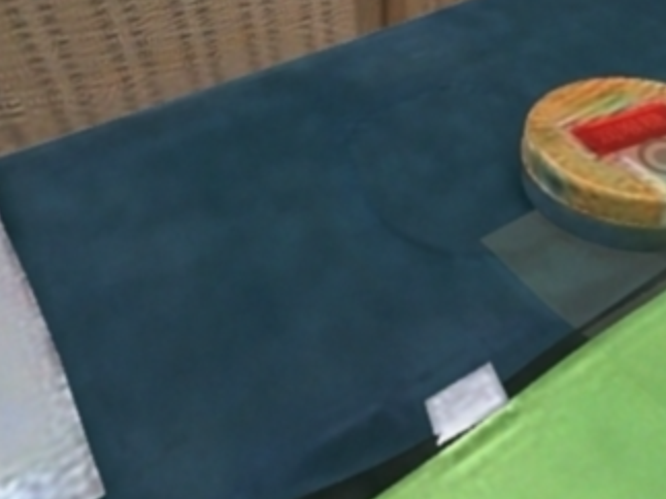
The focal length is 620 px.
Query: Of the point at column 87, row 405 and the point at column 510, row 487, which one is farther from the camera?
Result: point at column 87, row 405
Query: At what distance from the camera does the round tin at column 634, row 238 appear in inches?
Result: 7.6
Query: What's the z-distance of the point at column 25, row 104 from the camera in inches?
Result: 19.1
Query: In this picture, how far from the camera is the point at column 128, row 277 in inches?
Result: 8.5
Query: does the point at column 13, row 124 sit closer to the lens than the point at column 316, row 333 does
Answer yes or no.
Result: No
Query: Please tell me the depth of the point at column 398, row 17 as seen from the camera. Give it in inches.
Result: 29.0
